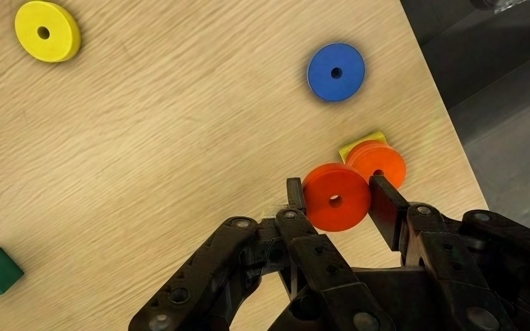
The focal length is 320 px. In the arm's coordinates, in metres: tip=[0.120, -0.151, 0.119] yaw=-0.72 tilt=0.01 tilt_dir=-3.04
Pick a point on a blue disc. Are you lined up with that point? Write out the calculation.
Blue disc: at (352, 75)
Where the gripper would land: (314, 149)
Error right in the image ≈ 0.022 m
Error up in the image ≈ 0.054 m
Image right, in the arm's axes = (cos(yaw), sin(yaw)) = (cos(-0.72), sin(-0.72)) = (0.752, -0.659)
Image up, in the arm's axes = (-sin(yaw), cos(yaw)) = (0.659, 0.752)
Move = error right * image right + error up * image up = 0.022 * (0.752, -0.659) + 0.054 * (0.659, 0.752) = (0.052, 0.026) m
New position = tip + move = (0.120, -0.151) + (0.052, 0.026) = (0.172, -0.125) m
Distance to move = sqrt(0.052^2 + 0.026^2) = 0.058 m
Lined up (within 0.02 m)? 0.058 >= 0.02, so no
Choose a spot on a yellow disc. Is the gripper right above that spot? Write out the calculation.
Yellow disc: at (67, 39)
Where the gripper would land: (314, 149)
Error right in the image ≈ -0.159 m
Error up in the image ≈ 0.084 m
Image right, in the arm's axes = (cos(yaw), sin(yaw)) = (cos(-0.72), sin(-0.72)) = (0.752, -0.659)
Image up, in the arm's axes = (-sin(yaw), cos(yaw)) = (0.659, 0.752)
Move = error right * image right + error up * image up = -0.159 * (0.752, -0.659) + 0.084 * (0.659, 0.752) = (-0.064, 0.168) m
New position = tip + move = (0.120, -0.151) + (-0.064, 0.168) = (0.056, 0.017) m
Distance to move = sqrt((-0.064)^2 + 0.168^2) = 0.180 m
Lined up (within 0.02 m)? 0.180 >= 0.02, so no
